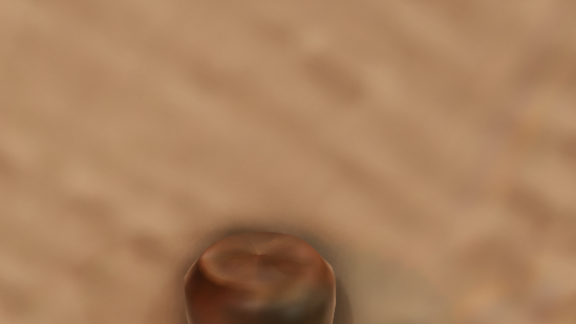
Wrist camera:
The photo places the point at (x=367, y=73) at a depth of 10.0 cm.
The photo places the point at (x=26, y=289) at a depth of 10.8 cm.
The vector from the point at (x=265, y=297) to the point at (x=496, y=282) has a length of 2.7 cm.
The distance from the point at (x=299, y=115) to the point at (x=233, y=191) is 1.0 cm.
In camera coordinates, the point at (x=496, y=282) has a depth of 10.7 cm.
